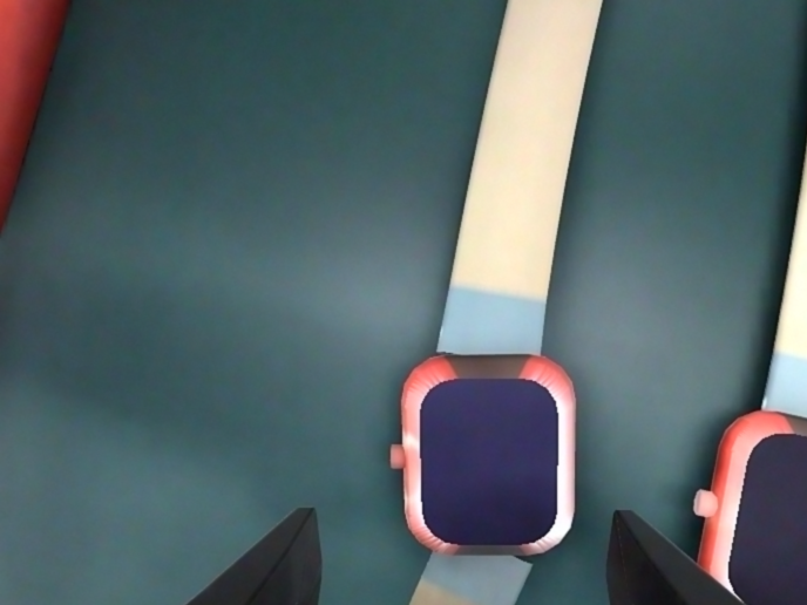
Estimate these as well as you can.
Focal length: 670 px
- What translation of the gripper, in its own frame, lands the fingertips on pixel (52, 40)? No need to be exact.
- left 9 centimetres; up 7 centimetres; forward 8 centimetres
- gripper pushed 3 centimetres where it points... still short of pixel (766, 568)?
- no
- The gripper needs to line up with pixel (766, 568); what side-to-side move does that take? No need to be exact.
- right 6 centimetres
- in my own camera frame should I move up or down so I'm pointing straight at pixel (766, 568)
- down
